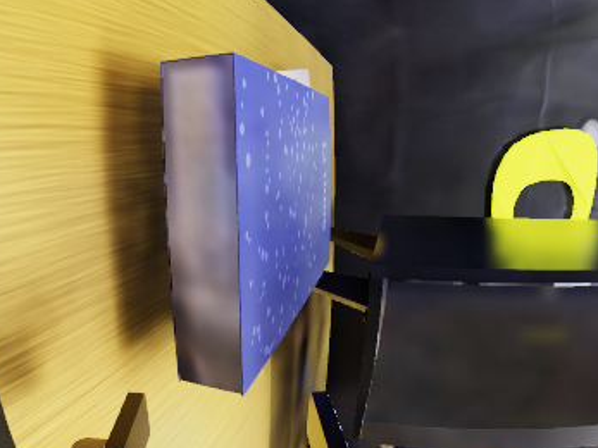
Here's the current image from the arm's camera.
distance from camera to the spot at pixel (74, 405)?
1) 17.2 centimeters
2) 34.8 centimeters
3) 70.2 centimeters
1
How far back from the blue book seen at (247, 161) is the spot at pixel (326, 185) along the optical axis?
1) 39.6 centimeters
2) 152.0 centimeters
3) 20.2 centimeters
4) 77.6 centimeters
3
Please compute the straight-line distance between the blue book seen at (247, 161) and the spot at pixel (74, 405).
1) 9.0 centimeters
2) 15.0 centimeters
2
Find the distance between the spot at pixel (433, 181) and the camera.
1) 98.2 centimeters
2) 67.0 centimeters
1
Where along the depth axis is the spot at pixel (214, 197), counting from the camera?
1) 8.2 centimeters
2) 3.8 centimeters
3) 1.7 centimeters
4) 17.9 centimeters
4
